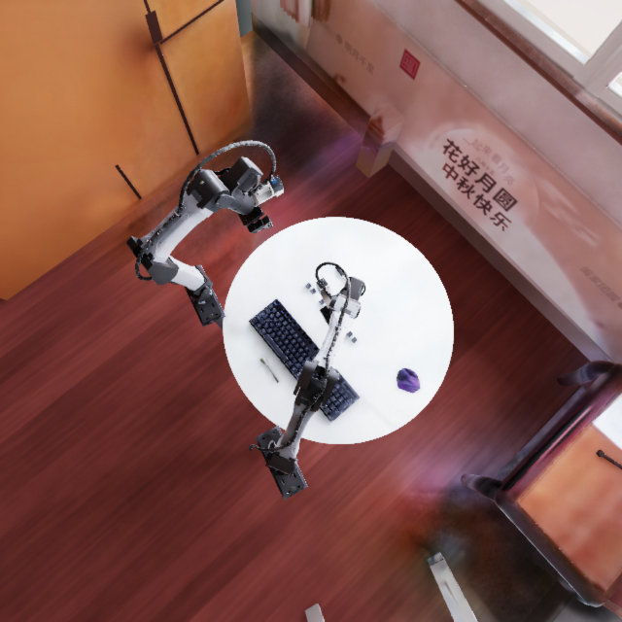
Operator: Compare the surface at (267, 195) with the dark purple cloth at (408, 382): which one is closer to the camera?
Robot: surface at (267, 195)
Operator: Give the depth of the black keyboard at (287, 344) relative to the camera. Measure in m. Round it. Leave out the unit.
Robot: 1.4
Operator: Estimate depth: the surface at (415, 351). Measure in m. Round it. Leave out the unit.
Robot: 1.4
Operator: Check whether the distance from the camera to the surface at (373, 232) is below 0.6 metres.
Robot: no
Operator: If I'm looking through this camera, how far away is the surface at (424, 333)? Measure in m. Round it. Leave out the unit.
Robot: 1.4
